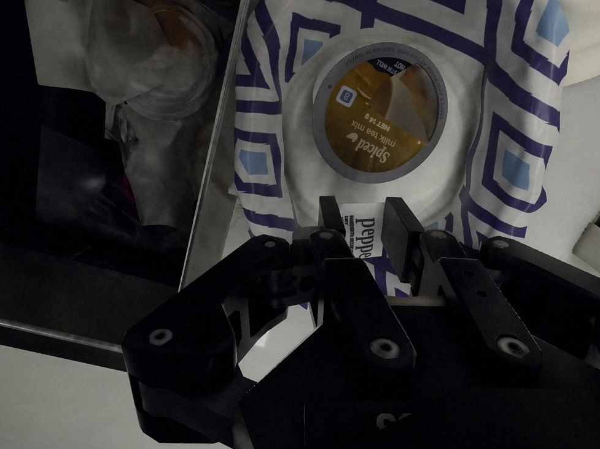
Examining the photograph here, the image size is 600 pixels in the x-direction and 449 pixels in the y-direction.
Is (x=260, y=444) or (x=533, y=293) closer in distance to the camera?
(x=260, y=444)

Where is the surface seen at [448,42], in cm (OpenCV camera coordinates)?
(6.3, -7.8, 16.6)

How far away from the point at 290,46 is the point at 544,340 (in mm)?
136

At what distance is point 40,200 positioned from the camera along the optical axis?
380 millimetres

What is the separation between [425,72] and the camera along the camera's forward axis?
0.136m

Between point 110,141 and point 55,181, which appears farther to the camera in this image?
point 110,141

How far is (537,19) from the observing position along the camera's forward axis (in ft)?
0.447

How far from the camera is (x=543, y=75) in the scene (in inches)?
5.43

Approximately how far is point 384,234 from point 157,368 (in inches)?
4.55

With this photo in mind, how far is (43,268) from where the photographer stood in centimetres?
28.8

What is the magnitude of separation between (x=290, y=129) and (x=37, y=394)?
0.246m

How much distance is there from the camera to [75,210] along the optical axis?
0.395m

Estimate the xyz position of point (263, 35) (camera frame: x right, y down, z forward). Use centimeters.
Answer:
(-1.3, -6.8, 14.1)

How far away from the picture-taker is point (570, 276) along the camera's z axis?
107 mm

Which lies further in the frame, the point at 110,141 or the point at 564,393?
the point at 110,141

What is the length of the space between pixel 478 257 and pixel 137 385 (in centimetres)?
10.6

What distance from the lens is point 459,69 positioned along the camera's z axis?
172mm
